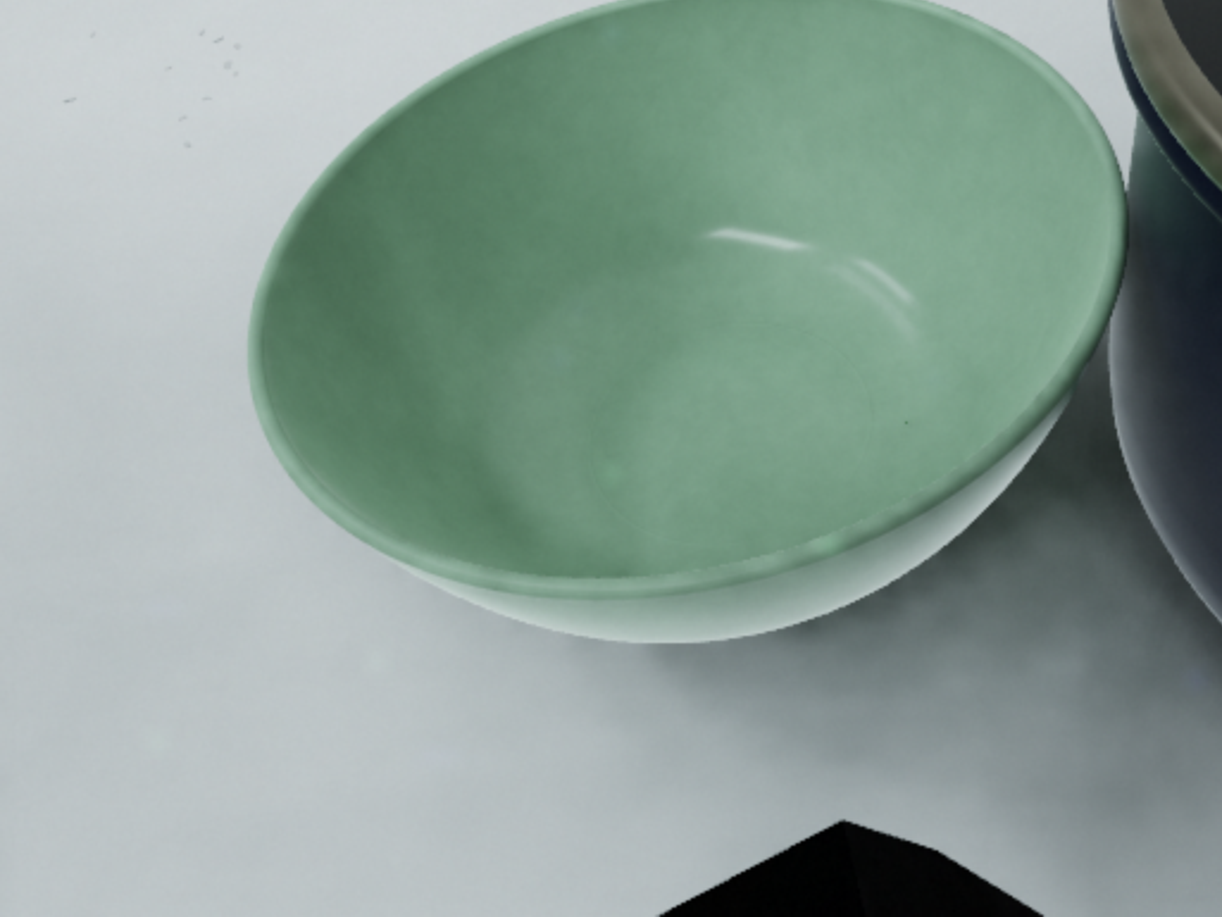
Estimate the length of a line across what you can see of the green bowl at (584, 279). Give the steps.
Actual size ~ 12.5 cm
Opposite edges: (250, 312), (1112, 312)
Apparent size = 1112 - 250 = 862 px
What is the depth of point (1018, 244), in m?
0.197
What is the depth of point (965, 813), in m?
0.172
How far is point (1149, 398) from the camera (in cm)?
16.8
